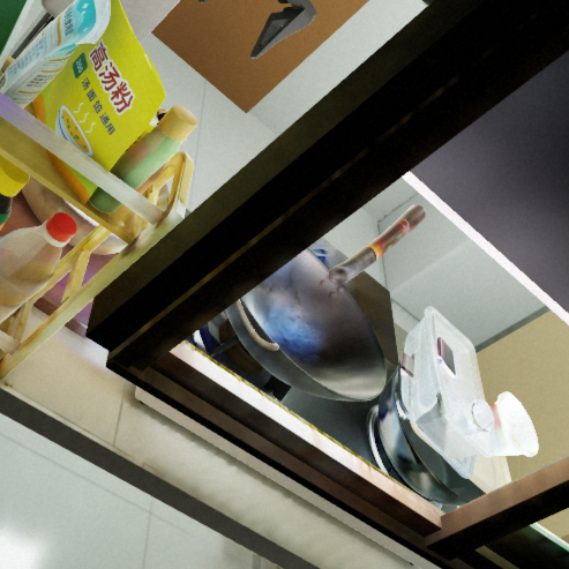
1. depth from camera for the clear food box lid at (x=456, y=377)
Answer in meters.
Roughly 1.365 metres.
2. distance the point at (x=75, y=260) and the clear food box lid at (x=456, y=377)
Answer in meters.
Close to 0.641 metres.
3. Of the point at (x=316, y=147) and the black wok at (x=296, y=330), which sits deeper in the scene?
The black wok at (x=296, y=330), I'd say.
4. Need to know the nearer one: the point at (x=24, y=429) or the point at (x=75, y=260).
The point at (x=75, y=260) is nearer the lens.
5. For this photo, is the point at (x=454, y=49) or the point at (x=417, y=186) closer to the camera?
That would be the point at (x=454, y=49).
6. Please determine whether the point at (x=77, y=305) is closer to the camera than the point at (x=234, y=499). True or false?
True.
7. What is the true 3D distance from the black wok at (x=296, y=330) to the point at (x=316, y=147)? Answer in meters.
~0.664 metres
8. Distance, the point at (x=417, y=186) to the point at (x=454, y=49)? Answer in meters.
Estimated: 0.266 metres.
